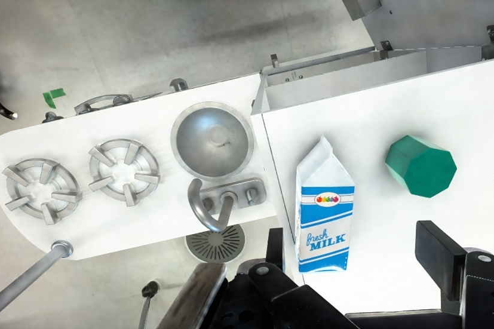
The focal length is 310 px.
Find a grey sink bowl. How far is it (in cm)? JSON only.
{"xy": [227, 137], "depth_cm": 69.6}
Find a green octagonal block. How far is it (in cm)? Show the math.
Location: (422, 168)
Edge pixels: (388, 151), (450, 182)
Apparent span = √((450 − 388)² + (182 − 151)²) = 69 px
True span ≈ 5.2 cm
Depth = focal length × true span / apparent span = 310 × 5.2 / 69 = 23.4 cm
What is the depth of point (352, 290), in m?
0.309
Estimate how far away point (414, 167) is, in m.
0.224
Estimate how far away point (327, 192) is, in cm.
22.3
